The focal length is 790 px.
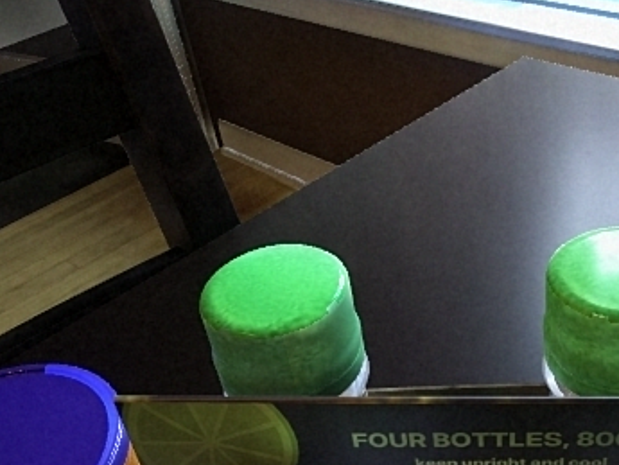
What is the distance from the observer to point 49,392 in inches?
10.93

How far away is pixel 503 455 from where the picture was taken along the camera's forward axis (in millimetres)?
108

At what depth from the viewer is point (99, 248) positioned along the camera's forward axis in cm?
194.2

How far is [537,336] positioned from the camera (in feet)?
1.13

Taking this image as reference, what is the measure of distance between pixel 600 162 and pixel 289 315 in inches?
14.98

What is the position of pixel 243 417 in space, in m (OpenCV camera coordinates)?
(-0.009, 0.026, 0.112)

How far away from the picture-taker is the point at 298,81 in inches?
72.57

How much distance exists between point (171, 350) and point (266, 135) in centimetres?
171.2

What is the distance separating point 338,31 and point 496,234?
1301mm

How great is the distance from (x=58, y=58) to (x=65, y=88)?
18mm

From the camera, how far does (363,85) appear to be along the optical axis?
1668 mm

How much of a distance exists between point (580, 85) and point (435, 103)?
0.99 metres

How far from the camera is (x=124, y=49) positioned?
1.469 ft

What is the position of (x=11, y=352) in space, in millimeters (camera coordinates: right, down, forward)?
(-162, 67, 451)

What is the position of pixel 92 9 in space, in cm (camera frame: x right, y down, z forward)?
(-11.1, -11.5, 43.5)

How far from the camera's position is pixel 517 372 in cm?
32.8

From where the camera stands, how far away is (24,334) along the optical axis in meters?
0.46
